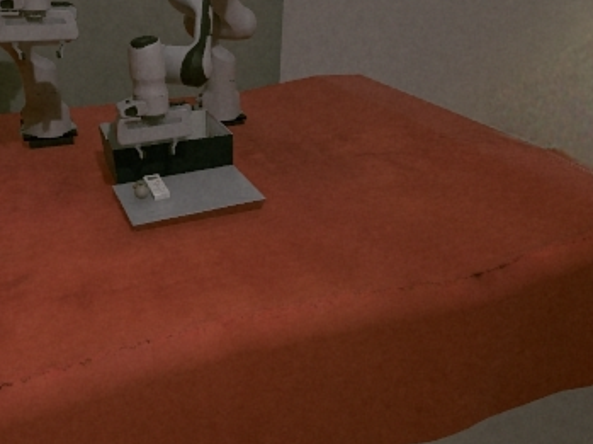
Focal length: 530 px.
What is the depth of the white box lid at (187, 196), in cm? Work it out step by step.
Physical size ~ 34.8 cm
Opposite edges: (124, 208), (252, 185)
Apparent size = sqrt((252 - 124)**2 + (208 - 185)**2) = 130 px
Distance = focal length * physical size / apparent size = 530 * 34.8 / 130 = 141.9 cm
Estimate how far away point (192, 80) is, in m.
1.325
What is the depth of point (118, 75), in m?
3.032
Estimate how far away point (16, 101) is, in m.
2.875
